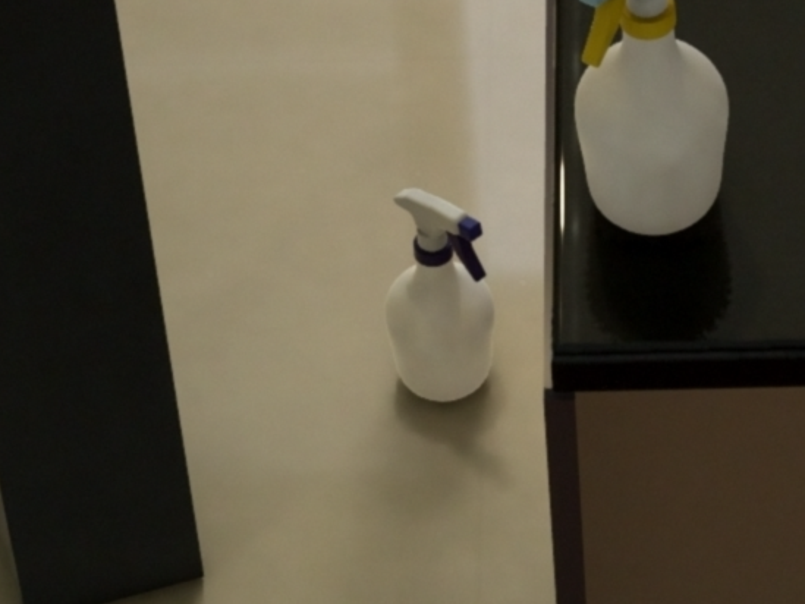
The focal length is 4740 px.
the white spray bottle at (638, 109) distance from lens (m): 2.65
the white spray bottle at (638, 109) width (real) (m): 0.08
